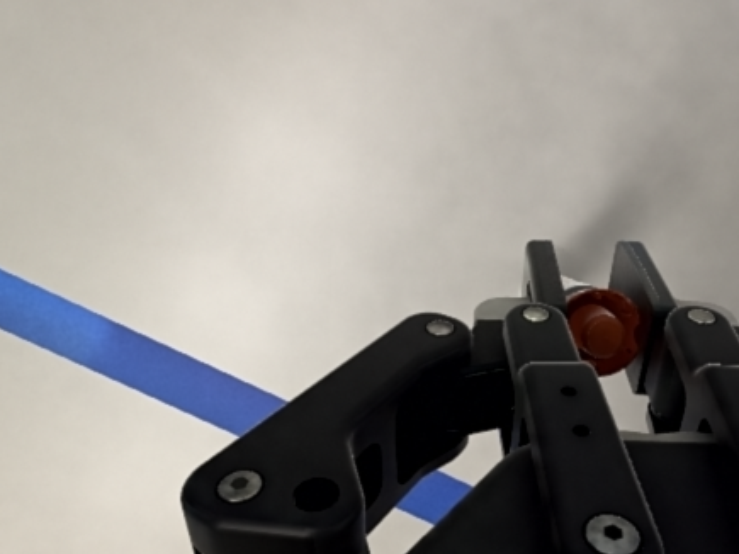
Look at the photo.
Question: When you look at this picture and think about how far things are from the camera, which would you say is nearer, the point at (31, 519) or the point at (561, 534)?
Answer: point at (561, 534)

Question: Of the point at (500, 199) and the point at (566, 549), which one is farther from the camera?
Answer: point at (500, 199)

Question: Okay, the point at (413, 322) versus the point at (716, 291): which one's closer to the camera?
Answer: point at (413, 322)

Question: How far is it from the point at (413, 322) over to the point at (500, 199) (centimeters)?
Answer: 14.8

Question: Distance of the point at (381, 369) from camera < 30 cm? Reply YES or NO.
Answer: YES

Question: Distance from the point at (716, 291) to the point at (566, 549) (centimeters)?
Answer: 21.7

